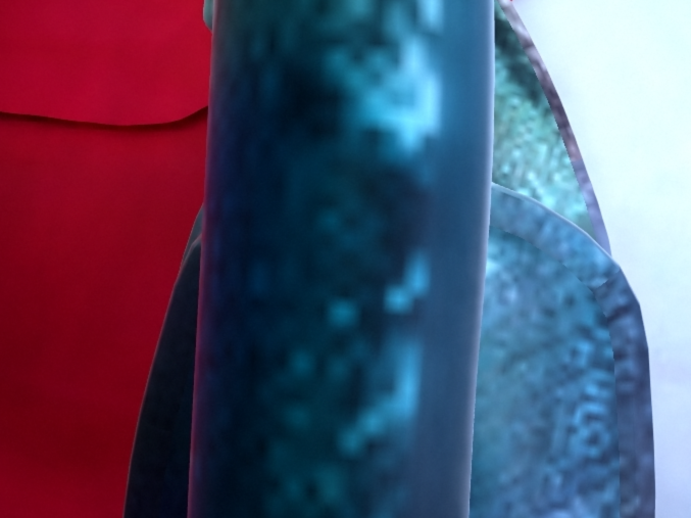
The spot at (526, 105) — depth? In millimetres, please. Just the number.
160
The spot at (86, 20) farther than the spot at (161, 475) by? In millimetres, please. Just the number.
79
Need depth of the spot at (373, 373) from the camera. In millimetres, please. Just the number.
57
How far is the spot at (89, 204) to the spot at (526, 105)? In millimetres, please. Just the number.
136
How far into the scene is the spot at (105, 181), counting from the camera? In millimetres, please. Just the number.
213
